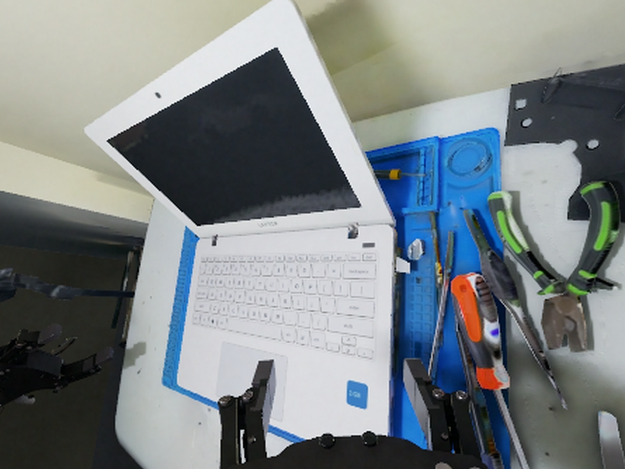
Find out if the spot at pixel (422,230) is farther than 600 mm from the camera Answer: No
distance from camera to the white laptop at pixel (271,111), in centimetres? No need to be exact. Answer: Roughly 23 cm
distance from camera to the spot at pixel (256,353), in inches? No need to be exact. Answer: Roughly 13 in
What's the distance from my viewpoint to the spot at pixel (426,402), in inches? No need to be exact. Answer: Roughly 5 in
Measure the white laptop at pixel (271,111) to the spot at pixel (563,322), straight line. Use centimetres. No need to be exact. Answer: Roughly 25 cm
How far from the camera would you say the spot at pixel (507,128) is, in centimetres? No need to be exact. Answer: Roughly 25 cm
